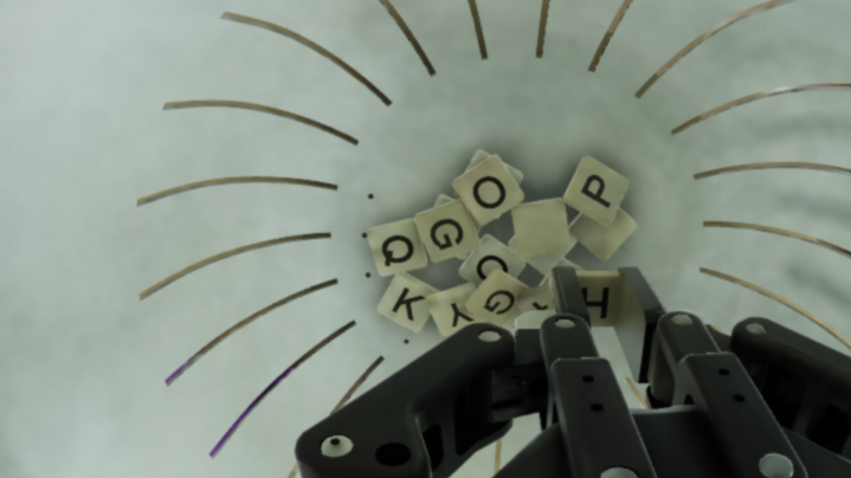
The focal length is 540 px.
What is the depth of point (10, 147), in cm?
6.8
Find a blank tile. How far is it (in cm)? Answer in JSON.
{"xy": [532, 231], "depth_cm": 18.7}
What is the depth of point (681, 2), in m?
0.140
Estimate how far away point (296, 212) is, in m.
0.184
